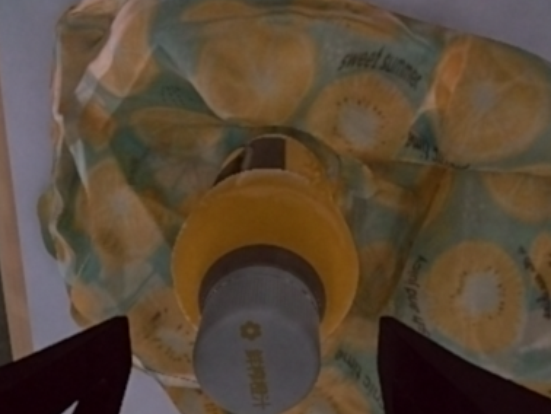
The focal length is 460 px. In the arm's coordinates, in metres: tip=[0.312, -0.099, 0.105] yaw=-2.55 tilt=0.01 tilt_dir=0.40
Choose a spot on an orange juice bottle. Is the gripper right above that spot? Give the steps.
Orange juice bottle: pixel (245, 210)
Spot straight below the gripper: (272, 164)
Error right in the image ≈ -0.004 m
Error up in the image ≈ 0.022 m, after correcting for the viewing angle (in raw pixels, the point is below the landing spot)
Image right, in the arm's axes = (cos(yaw), sin(yaw)) = (cos(-2.55), sin(-2.55)) = (-0.830, -0.558)
Image up, in the arm's axes = (-sin(yaw), cos(yaw)) = (0.558, -0.830)
Move = error right × image right + error up × image up = -0.004 × (-0.830, -0.558) + 0.022 × (0.558, -0.830) = (0.016, -0.016) m
New position = tip + move = (0.312, -0.099) + (0.016, -0.016) = (0.328, -0.115) m
Length of the move = √(0.016² + (-0.016)²) = 0.023 m
Lined up (within 0.02 m)? 0.023 ≥ 0.02, so no
